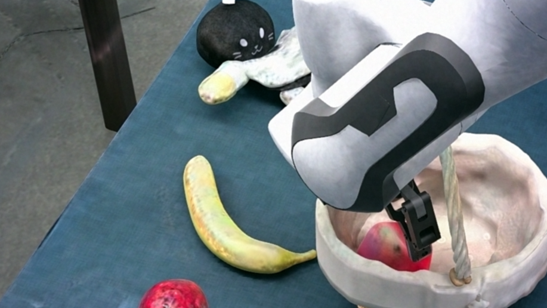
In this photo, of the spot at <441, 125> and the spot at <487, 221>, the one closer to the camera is the spot at <441, 125>.
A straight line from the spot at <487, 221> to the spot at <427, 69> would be fifty-five centimetres long.
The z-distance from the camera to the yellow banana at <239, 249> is one hundred forty-two centimetres.
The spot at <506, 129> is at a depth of one hundred fifty-five centimetres.
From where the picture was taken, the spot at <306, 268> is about one hundred forty-three centimetres away.
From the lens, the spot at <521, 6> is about eighty-two centimetres away.
